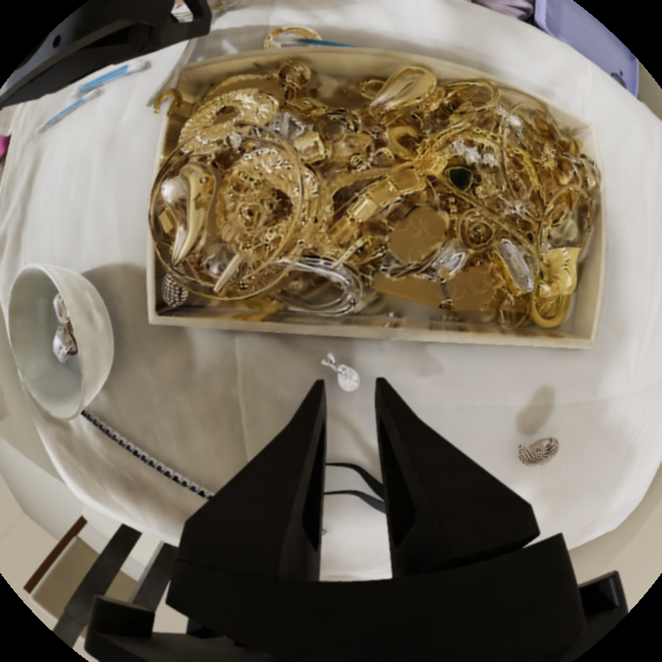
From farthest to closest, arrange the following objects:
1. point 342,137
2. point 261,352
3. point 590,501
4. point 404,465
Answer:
1. point 590,501
2. point 261,352
3. point 342,137
4. point 404,465

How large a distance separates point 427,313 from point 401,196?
5.0 centimetres

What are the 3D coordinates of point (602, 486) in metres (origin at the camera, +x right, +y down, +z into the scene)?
(0.262, 0.151, 0.152)

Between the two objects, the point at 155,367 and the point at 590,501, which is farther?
the point at 590,501

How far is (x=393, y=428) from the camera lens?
7.4 centimetres

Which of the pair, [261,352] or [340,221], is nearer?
[340,221]

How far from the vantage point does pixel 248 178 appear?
0.090 m

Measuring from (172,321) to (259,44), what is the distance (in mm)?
148

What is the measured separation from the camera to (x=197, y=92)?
0.305 ft

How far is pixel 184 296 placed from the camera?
10.9 cm

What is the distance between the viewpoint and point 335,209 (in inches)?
3.98

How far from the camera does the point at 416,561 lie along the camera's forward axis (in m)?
0.047

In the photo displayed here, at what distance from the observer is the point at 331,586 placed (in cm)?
2.9

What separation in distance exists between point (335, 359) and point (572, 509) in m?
0.276

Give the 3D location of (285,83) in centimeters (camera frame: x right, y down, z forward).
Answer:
(-1.9, -10.6, 8.7)

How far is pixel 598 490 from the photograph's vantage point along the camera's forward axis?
15.3 centimetres

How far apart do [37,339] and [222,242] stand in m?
0.151
